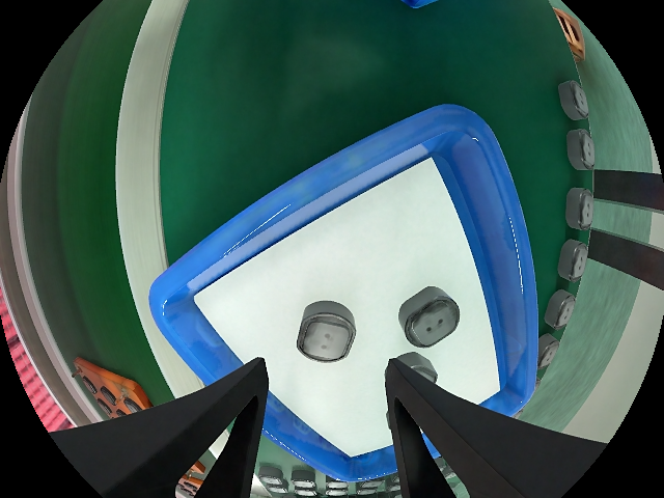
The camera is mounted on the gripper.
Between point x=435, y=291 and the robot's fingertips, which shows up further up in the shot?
point x=435, y=291
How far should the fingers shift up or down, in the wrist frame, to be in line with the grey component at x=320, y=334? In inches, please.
0.2 inches up
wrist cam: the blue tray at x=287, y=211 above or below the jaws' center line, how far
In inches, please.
2.3 inches up
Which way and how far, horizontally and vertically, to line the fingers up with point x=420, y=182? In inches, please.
1.6 inches to the right / 2.7 inches up
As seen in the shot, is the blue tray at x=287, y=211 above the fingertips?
yes
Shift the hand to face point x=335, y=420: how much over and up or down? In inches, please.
0.2 inches to the right / 3.2 inches down
